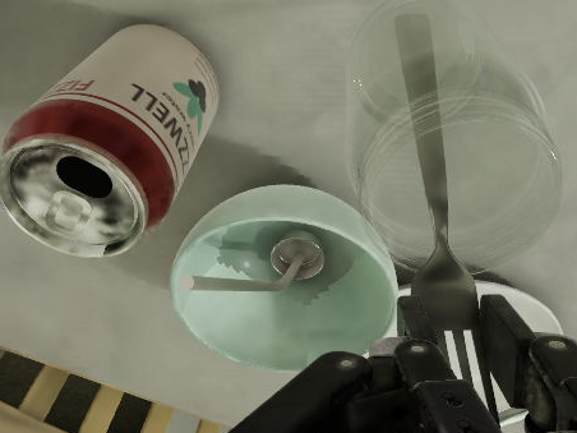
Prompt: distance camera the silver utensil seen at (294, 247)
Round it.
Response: Approximately 0.35 m.

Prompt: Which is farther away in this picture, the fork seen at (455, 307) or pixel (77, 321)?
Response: Farther: pixel (77, 321)

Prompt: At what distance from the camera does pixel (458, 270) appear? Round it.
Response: Around 0.17 m.

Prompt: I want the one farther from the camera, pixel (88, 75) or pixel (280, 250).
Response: Pixel (280, 250) sits farther back.

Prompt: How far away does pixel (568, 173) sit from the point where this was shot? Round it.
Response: The camera is 0.29 m from pixel (568, 173).

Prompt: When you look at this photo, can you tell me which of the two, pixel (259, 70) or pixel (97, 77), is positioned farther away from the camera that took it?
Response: Pixel (259, 70) is the more distant one.

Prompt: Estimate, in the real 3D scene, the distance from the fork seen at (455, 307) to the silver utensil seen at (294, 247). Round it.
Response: Just about 0.19 m.

